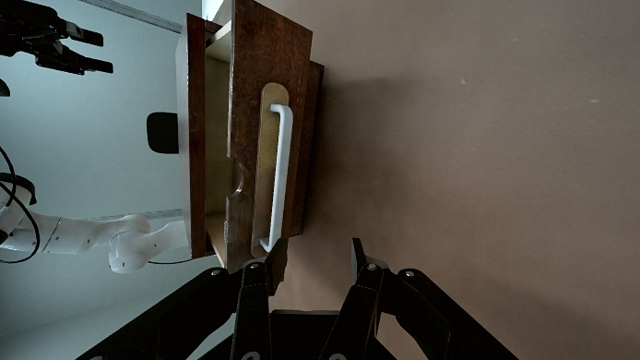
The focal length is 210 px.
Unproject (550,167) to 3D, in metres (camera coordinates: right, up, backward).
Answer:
(0.181, 0.010, -0.154)

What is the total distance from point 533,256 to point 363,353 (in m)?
0.192

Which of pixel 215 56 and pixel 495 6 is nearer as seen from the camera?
pixel 495 6

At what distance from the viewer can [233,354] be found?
6.2cm

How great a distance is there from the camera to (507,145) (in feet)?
0.573

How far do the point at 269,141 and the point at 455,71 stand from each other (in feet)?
0.677

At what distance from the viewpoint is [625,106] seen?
0.126 m

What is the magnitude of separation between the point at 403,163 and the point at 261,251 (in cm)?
21.1

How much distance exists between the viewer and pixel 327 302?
1.304 feet

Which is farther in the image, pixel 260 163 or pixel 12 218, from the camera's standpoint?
pixel 12 218

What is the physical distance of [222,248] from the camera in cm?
34.6

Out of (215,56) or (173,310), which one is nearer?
(173,310)

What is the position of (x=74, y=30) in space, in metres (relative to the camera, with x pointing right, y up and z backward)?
(-0.402, 0.245, -0.358)

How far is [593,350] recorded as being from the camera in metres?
0.139

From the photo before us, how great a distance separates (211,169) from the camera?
1.397ft

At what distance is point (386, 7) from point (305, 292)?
1.743 ft

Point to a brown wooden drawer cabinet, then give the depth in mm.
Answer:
[240,210], 234 mm

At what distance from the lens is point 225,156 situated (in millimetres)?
435
